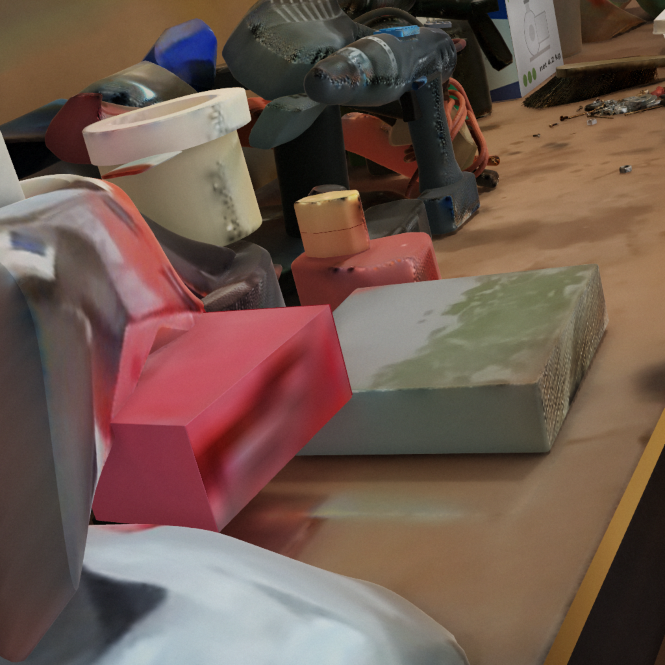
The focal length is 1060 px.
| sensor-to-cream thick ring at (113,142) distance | 71.2 cm |
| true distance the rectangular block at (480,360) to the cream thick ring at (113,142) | 28.9 cm |
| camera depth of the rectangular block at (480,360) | 62.7 cm |
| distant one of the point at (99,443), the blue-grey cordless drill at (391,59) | the blue-grey cordless drill at (391,59) |
